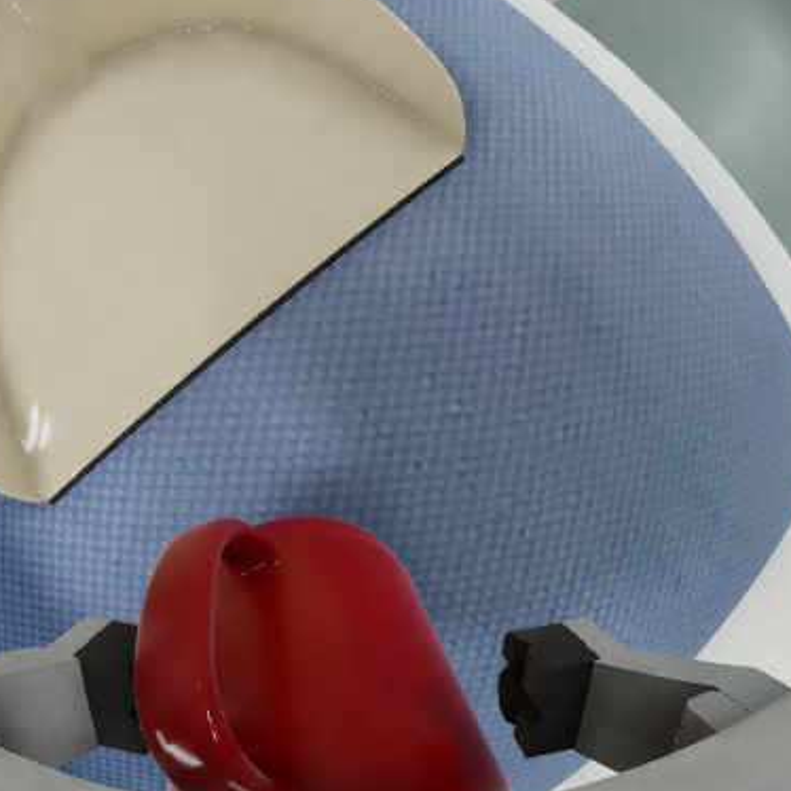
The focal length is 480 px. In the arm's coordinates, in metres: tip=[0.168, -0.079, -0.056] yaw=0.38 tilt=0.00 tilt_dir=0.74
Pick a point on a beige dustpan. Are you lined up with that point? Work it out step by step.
Beige dustpan: at (166, 218)
Going straight down, the gripper lands at: (336, 653)
Error right in the picture ~ -0.065 m
Error up in the picture ~ 0.115 m
Picture right, in the arm's axes = (cos(yaw), sin(yaw)) = (cos(0.38), sin(0.38)) = (0.929, 0.371)
Picture up, in the arm's axes = (-sin(yaw), cos(yaw)) = (-0.371, 0.929)
Move = error right * picture right + error up * picture up = -0.065 * (0.929, 0.371) + 0.115 * (-0.371, 0.929) = (-0.103, 0.083) m
New position = tip + move = (0.168, -0.079) + (-0.103, 0.083) = (0.065, 0.004) m
Distance to move = sqrt((-0.103)**2 + 0.083**2) = 0.132 m
Lined up (within 0.02 m)? 0.132 >= 0.02, so no
